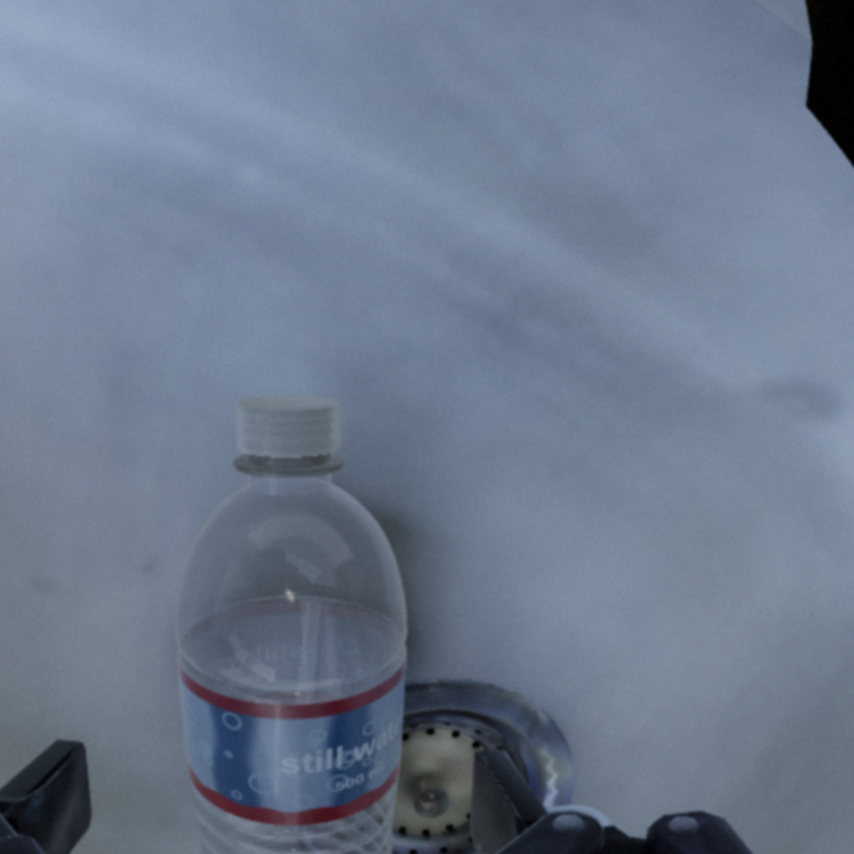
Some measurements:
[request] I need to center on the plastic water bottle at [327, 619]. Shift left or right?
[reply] Right, no doubt.
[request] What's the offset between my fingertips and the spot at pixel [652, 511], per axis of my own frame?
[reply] 5 inches to the right, 2 inches up and 3 inches forward to reach the spot at pixel [652, 511].
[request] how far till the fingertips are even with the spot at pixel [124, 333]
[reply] Approximately 2 inches.
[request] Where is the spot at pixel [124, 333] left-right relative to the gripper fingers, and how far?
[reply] My estimate is 2 inches to the left.
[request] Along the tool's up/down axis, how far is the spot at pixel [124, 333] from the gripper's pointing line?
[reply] Roughly 5 inches up.
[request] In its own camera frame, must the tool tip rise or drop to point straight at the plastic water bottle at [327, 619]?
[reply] Camera frame says up.
